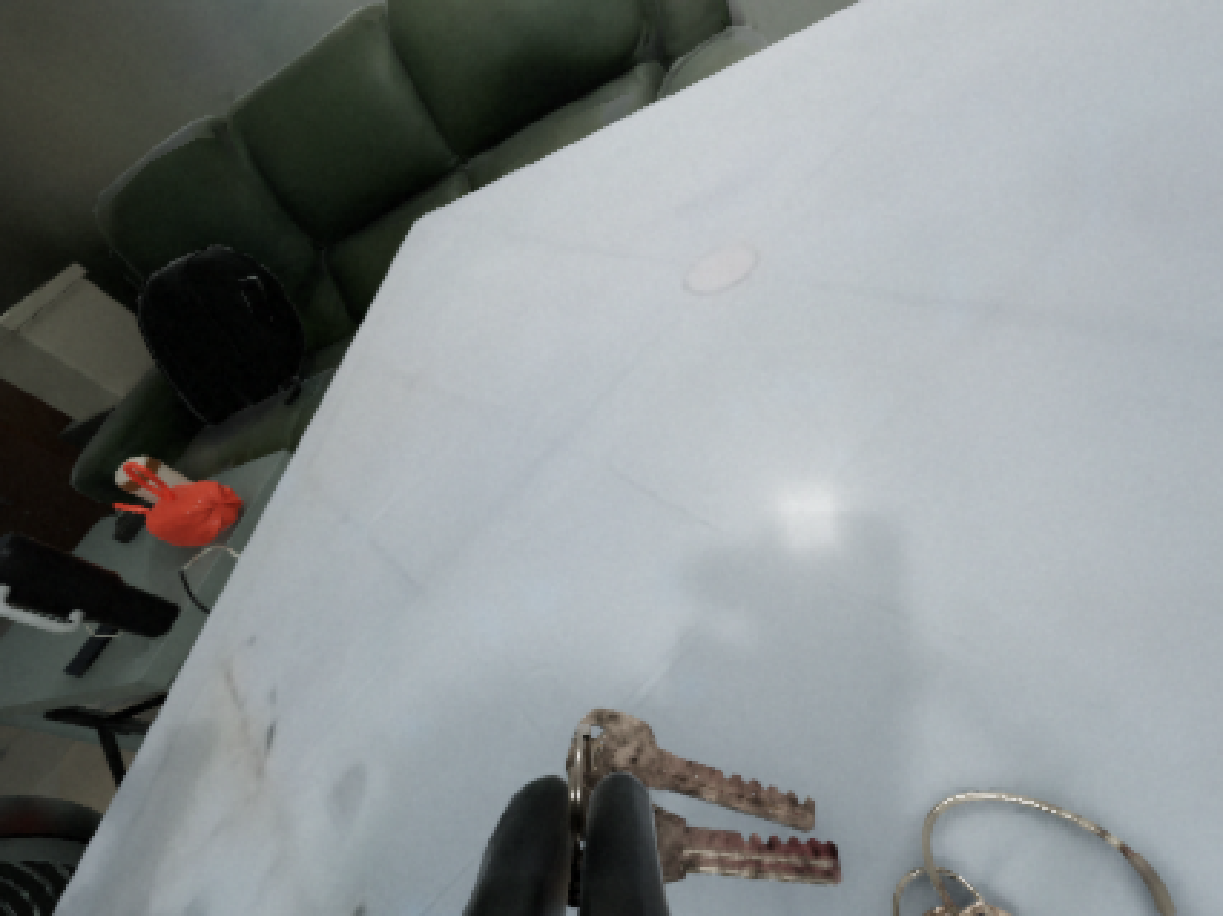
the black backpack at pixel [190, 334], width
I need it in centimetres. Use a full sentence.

The black backpack at pixel [190, 334] has a width of 43.7 cm.

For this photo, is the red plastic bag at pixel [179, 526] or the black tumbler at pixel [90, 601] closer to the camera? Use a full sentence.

From the camera's viewpoint, the closer of the red plastic bag at pixel [179, 526] and the black tumbler at pixel [90, 601] is the black tumbler.

